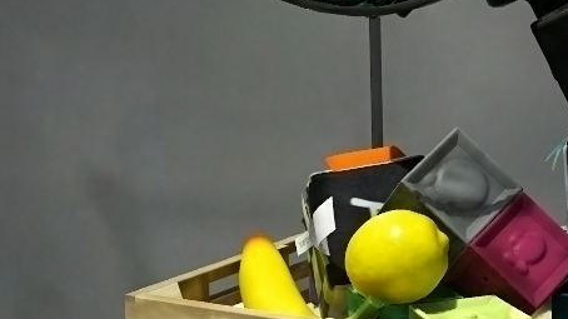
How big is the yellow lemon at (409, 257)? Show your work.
Real size ~ 5.8 cm
Edges: (345, 257), (447, 257)
Size in the image = 447 - 345 = 102 px
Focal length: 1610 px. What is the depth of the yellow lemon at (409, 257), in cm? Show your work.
Distance = focal length * real size / size in the image = 1610 * 5.8 / 102 = 91.5 cm
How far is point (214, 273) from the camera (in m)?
1.027
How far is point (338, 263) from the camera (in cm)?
96.2
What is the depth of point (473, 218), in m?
0.929
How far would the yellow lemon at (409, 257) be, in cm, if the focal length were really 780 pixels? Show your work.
Distance = focal length * real size / size in the image = 780 * 5.8 / 102 = 44.4 cm
